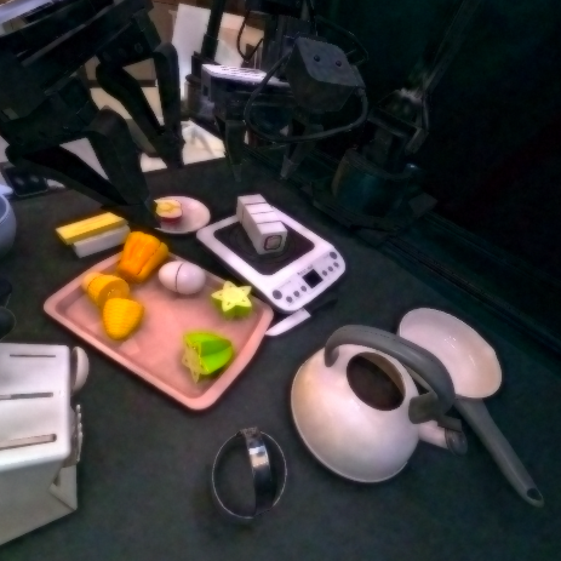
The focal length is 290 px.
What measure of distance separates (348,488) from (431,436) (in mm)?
84

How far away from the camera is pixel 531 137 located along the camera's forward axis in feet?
1.588

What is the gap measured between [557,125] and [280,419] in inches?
23.49

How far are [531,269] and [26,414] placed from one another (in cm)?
70.8

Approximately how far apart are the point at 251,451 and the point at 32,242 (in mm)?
393

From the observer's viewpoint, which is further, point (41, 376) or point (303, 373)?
point (303, 373)

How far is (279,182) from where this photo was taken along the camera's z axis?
633mm

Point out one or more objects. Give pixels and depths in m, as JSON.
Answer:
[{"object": "white frying pan", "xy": [469, 366], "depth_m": 0.371}, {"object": "white toy appliance", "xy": [301, 274], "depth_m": 0.390}, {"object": "white kettle", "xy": [348, 411], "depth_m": 0.240}]

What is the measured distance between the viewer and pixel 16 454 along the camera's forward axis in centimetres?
13.9

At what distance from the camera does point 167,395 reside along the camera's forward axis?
11.11 inches

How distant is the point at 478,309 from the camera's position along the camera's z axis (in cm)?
46.3

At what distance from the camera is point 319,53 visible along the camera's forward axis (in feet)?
0.749

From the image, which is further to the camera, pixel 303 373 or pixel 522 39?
pixel 522 39

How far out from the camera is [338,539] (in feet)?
0.770

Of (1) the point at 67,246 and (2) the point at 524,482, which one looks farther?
(1) the point at 67,246

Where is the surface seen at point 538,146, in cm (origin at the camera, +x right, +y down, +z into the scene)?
(42.0, -22.1, 48.0)

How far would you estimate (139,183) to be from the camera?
0.521ft

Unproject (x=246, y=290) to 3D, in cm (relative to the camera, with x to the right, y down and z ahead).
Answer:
(-4.2, 1.1, 35.0)
